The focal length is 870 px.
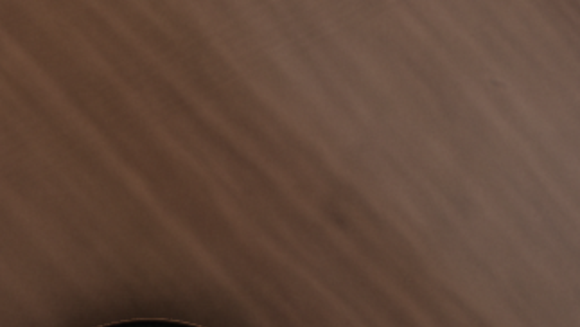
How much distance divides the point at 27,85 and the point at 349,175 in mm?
52

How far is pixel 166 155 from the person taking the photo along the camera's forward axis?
133mm

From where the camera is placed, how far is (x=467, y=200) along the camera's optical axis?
136mm

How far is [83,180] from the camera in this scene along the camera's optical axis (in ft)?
0.43

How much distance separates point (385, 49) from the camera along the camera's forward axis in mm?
140

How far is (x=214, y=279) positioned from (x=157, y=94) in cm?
3.0

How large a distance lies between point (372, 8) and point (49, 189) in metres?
0.06

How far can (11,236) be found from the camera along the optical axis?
12.8 centimetres

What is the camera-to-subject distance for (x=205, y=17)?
0.454 ft

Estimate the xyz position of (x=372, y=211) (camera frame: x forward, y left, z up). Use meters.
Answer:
(0.134, -0.013, -0.007)

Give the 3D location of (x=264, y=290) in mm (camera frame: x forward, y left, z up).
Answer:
(130, 4, -19)

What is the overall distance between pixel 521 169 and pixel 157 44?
0.201 ft

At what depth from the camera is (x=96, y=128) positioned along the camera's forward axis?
0.435 ft

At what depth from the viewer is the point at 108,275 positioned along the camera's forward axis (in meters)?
0.13

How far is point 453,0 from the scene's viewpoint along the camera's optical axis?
0.470 ft

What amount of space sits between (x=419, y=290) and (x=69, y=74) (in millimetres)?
63

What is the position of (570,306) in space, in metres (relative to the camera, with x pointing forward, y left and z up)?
(0.134, -0.043, -0.022)

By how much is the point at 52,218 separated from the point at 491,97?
0.07 metres
